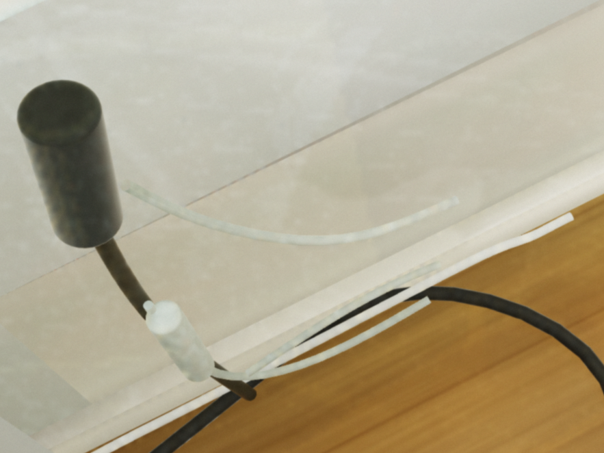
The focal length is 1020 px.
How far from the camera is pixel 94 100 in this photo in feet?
1.05

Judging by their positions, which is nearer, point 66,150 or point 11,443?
point 11,443

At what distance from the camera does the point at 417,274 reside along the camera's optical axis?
52.5cm

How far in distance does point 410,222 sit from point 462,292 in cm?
12.1

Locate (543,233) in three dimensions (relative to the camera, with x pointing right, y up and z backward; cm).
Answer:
(14.0, -0.4, -59.2)

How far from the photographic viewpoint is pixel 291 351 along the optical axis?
572 mm

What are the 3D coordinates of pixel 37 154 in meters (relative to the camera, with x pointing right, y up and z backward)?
(-0.083, 0.022, -0.322)

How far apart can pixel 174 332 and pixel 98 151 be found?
126 millimetres

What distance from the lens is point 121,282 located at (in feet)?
1.35

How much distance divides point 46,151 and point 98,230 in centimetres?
5.3

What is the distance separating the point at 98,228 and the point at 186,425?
0.764 feet

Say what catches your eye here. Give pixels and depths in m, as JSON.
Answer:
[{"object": "thin white strip", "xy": [506, 243], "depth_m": 0.585}]

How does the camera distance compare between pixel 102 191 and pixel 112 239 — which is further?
pixel 112 239

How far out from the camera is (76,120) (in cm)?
31.6

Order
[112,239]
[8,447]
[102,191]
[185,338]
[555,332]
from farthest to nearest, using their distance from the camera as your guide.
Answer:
[555,332] → [185,338] → [112,239] → [102,191] → [8,447]

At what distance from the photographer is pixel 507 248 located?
58.5 centimetres

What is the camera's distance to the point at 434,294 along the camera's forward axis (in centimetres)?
58.1

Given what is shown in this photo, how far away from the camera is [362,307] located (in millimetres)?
584
